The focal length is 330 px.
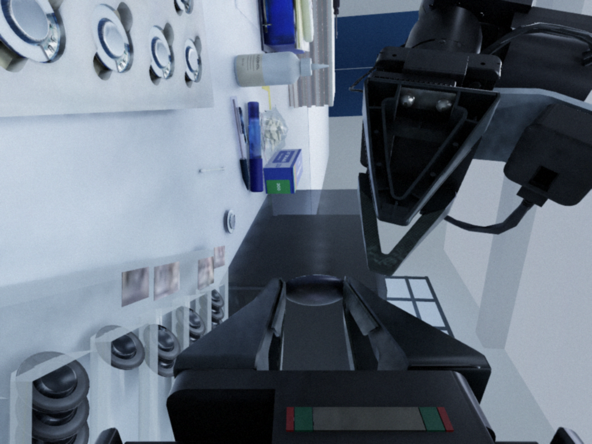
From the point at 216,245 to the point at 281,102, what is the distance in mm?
528

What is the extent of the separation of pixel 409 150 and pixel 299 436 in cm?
19.3

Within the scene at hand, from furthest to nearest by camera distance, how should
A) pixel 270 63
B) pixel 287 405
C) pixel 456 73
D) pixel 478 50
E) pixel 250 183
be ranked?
1. pixel 250 183
2. pixel 270 63
3. pixel 478 50
4. pixel 456 73
5. pixel 287 405

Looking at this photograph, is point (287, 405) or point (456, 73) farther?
point (456, 73)

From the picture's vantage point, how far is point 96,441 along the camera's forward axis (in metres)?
0.07

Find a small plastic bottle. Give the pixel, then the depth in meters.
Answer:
(262,65), 0.454 meters

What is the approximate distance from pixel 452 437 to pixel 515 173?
18.1 cm

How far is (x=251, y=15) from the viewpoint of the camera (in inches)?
21.46

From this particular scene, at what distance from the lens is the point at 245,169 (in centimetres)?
49.3

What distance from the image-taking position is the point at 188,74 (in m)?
0.26

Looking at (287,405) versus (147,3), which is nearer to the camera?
(287,405)

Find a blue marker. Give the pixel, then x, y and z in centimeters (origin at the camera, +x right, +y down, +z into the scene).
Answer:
(254, 141), at (-6.5, -12.6, 52.3)

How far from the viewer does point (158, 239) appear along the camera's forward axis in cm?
27.7

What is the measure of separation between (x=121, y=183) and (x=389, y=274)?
18.7 cm

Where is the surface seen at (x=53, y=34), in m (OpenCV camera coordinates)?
(-0.103, -0.079, 0.142)

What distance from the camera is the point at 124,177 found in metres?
0.23

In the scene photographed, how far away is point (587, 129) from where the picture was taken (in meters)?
0.17

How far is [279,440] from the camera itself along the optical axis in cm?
6.5

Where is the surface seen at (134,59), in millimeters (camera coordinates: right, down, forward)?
(-93, -94, 193)
